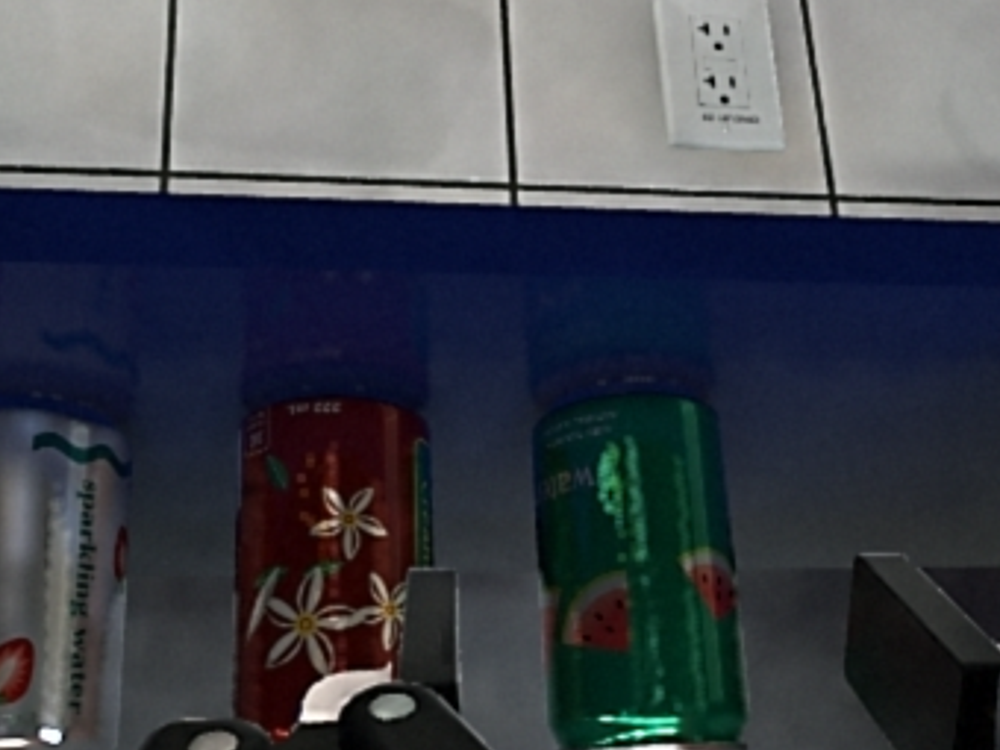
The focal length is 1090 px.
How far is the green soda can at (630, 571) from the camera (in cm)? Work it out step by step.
True size ≈ 5.5 cm
Opposite edges: (538, 577), (735, 566)
Size in pixels = √((735 − 538)² + (577 − 566)²) = 197 px
Distance from the camera = focal length × true size / size in pixels = 1090 × 5.5 / 197 = 30.4 cm
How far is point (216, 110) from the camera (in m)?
0.639
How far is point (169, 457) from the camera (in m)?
0.362
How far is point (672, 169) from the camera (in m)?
0.669
